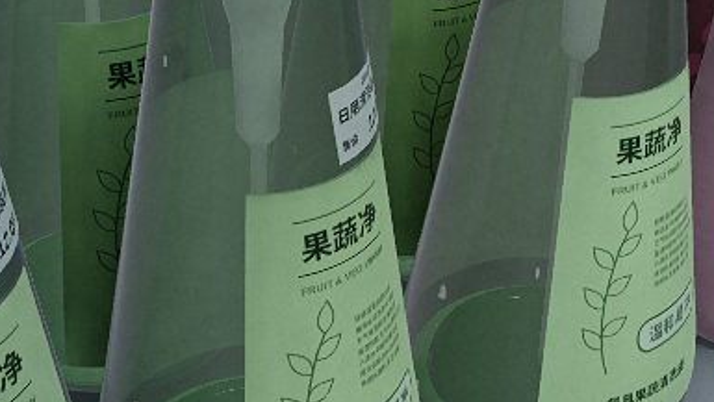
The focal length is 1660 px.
Question: Given pixel (x=82, y=158) and pixel (x=51, y=378), return the one farther from the camera. Use a full sentence.
Answer: Looking at pixel (x=82, y=158) and pixel (x=51, y=378), the one further back is pixel (x=82, y=158).

Question: Determine whether pixel (x=373, y=201) is positioned at a distance of less than 0.2 m from the camera.
Answer: nope

Question: What depth would a depth sensor at the camera report for pixel (x=384, y=280)? Use a full sentence.
Answer: The range from the camera to pixel (x=384, y=280) is 0.40 m.

Question: Who is nearer to the camera, pixel (x=349, y=110) or pixel (x=89, y=43)? Use a full sentence.
Answer: Pixel (x=349, y=110) and pixel (x=89, y=43) differ in depth, and the closer of them is pixel (x=349, y=110).

Question: What's the camera's distance to pixel (x=397, y=176)? Use a full sentence.
Answer: From the look of it, pixel (x=397, y=176) is 0.51 m from the camera.

Question: How far is pixel (x=373, y=201) to pixel (x=349, y=110)? Use a full sentence.
Answer: Measured point to point, pixel (x=373, y=201) and pixel (x=349, y=110) are 0.03 m apart.

